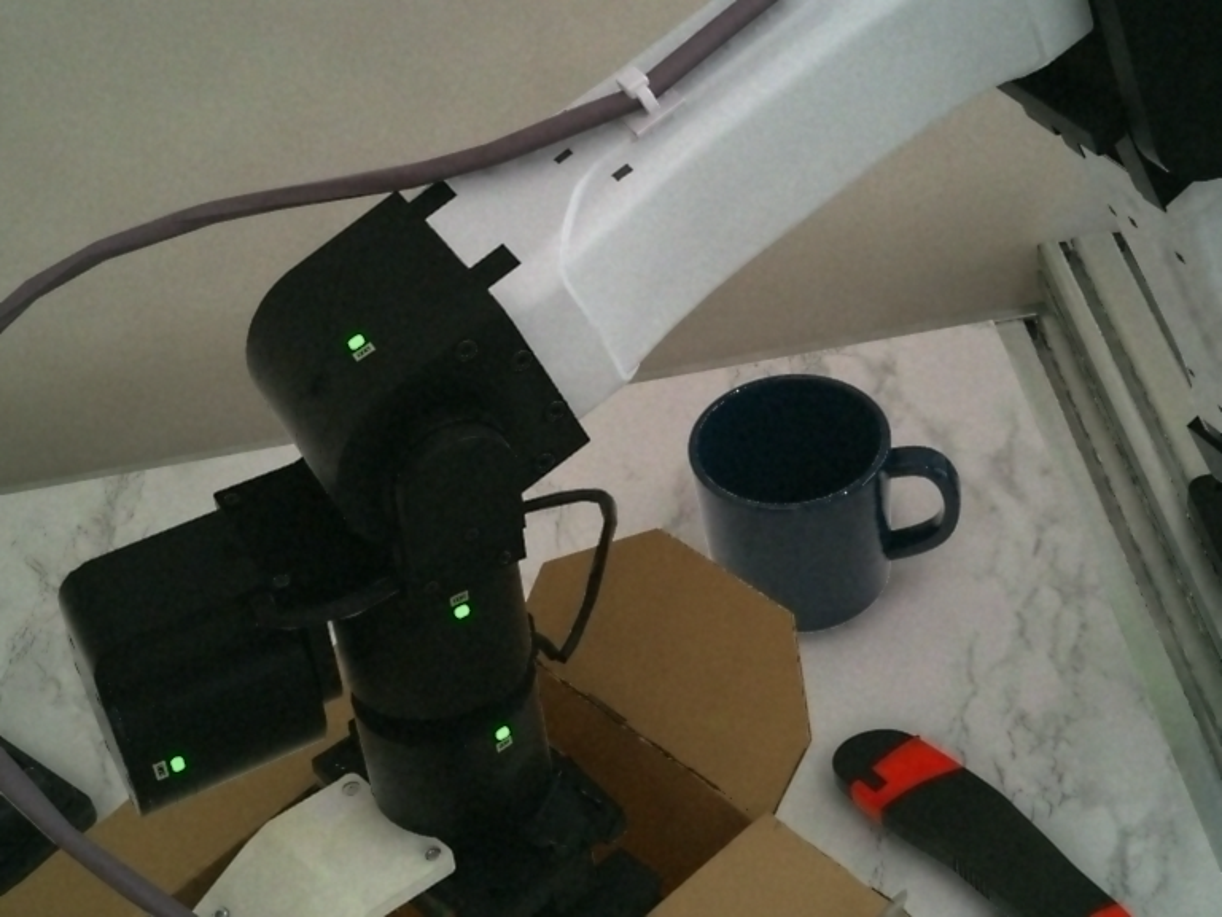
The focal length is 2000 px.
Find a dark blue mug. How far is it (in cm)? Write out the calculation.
Position in the image: (783, 481)
Endpoints: (708, 407), (890, 560)
Size in pixels = √((890 − 708)² + (560 − 407)²) = 238 px
Actual size ≈ 10.9 cm
Distance from the camera = focal length × actual size ÷ size in pixels = 2000 × 10.9 ÷ 238 = 91.6 cm
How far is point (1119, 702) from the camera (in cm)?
86.6
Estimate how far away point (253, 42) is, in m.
0.983
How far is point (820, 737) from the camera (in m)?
0.874
